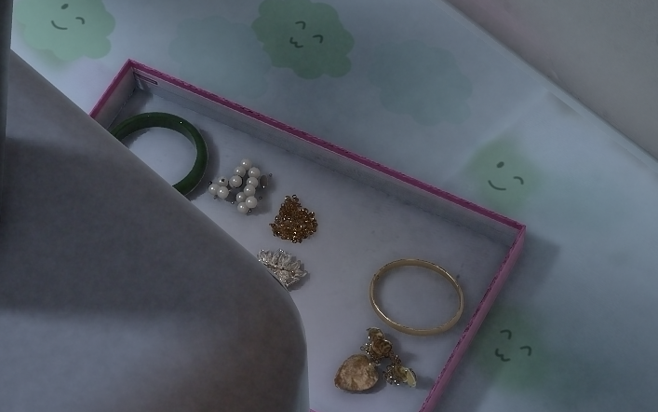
> What depth does the camera see the gold bangle located at x=427, y=332 at? Give it in m.
1.57 metres.
> What depth does the camera see the silver leafy brooch located at x=261, y=256 at? Give it in m.
1.61 metres.
> What depth does the camera see the golden-brown beaded jewelry located at x=289, y=203 at? Give it in m.
1.63 metres.
> What depth does the camera see the spot at x=188, y=170 at? Give it in m.
1.65 metres.
> What depth does the camera see the amber gem pendant located at x=366, y=377 at? Give it in m.
1.55 metres.
> What depth does the camera see the spot at x=468, y=322 at? Give it in m.
1.58 metres.
> What depth would a depth sensor at the camera report for the green jade bangle located at x=199, y=144? Give it in m.
1.65 metres.
> For my depth test, please say which of the spot at x=136, y=321 and the spot at x=574, y=406 is the farther object.
The spot at x=574, y=406.
